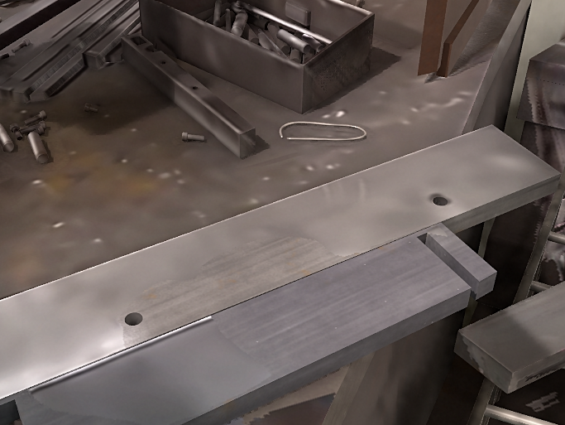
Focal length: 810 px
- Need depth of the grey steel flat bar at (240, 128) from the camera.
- Close to 562 mm.
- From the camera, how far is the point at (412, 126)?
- It's about 606 mm away.
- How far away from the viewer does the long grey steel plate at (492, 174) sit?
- Roughly 533 mm.
